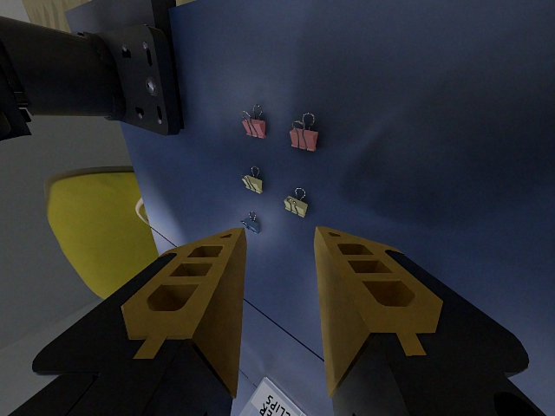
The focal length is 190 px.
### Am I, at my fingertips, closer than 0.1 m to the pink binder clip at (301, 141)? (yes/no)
yes

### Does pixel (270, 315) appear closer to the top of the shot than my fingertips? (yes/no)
no

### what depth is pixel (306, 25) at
0.088 m

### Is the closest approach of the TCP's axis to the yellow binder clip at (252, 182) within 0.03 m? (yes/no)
yes

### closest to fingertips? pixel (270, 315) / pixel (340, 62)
pixel (340, 62)

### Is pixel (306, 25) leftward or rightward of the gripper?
right

